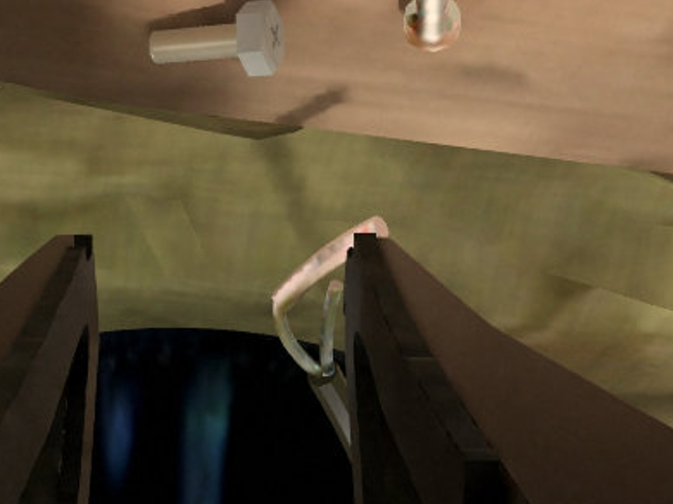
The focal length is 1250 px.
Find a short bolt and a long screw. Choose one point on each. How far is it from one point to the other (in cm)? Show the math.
Short bolt: pixel (240, 38), depth ~ 17.7 cm
Long screw: pixel (425, 26), depth ~ 17.7 cm
Offset across the image ~ 2.6 cm
Depth offset = 17.7 - 17.7 = 0.0 cm
Distance = sqrt(offset across the image**2 + depth offset**2) = sqrt(2.6**2 + 0.0**2) = 2.6 cm
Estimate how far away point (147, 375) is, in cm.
24.4
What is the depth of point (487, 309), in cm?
25.9
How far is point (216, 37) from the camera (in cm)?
18.1
